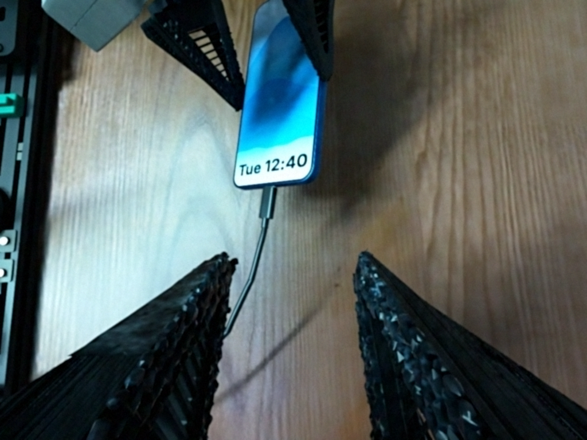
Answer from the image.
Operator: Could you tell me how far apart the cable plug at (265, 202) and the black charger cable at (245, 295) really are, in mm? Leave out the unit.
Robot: 63
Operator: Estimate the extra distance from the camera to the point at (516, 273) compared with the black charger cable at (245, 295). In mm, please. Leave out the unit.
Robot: 81
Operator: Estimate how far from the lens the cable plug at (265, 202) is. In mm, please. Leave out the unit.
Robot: 186
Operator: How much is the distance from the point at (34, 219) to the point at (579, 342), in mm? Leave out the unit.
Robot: 536
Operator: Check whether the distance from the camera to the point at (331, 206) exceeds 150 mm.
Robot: Yes.
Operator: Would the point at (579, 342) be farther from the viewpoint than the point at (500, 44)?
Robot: No.
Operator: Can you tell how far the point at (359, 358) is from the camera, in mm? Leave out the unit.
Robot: 251
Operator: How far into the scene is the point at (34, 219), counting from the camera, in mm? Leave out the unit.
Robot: 276
